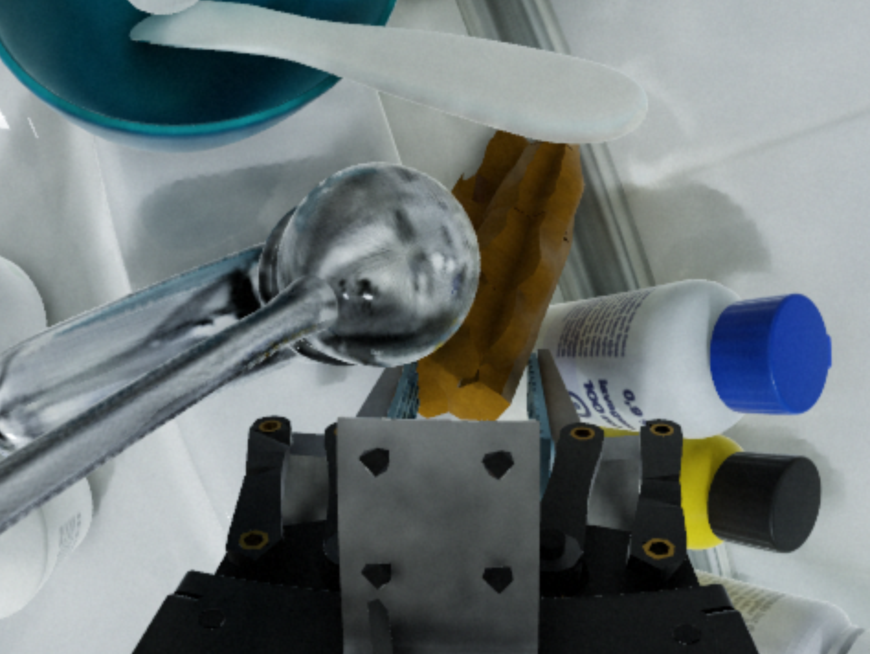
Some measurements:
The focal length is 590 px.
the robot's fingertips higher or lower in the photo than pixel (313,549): higher
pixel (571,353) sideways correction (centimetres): right 3.6
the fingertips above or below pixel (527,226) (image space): below
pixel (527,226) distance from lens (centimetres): 21.9
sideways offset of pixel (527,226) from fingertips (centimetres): right 2.0
